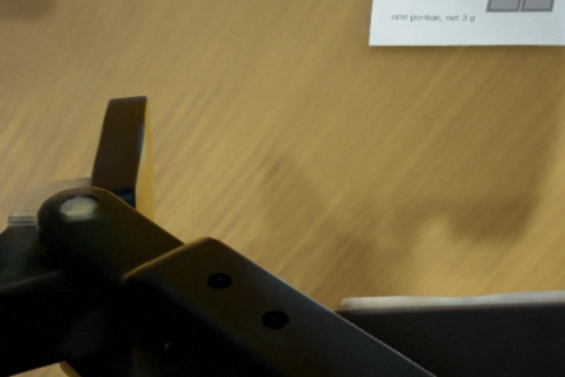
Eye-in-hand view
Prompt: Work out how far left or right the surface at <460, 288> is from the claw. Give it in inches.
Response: right 2.0

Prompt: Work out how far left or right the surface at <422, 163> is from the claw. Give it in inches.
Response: right 1.3

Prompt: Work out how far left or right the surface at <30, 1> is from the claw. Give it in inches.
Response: left 3.0

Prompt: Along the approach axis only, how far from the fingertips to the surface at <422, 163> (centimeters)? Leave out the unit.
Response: 6.6

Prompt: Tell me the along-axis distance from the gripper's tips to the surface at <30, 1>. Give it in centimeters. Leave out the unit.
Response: 6.3

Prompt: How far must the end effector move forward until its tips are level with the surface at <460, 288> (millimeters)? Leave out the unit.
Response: 66

